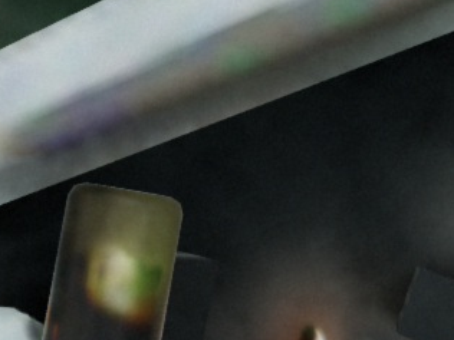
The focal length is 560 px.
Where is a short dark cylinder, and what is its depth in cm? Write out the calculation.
Pixel: (84, 339)
Edges: (49, 304), (163, 324)
Span in pixels = √((163 − 49)² + (324 − 304)²) = 116 px
Physical span ≈ 2.2 cm
Depth = focal length × physical span / span in pixels = 560 × 2.2 / 116 = 10.6 cm
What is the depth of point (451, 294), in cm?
12.8
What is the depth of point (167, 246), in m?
0.109
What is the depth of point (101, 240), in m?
0.103
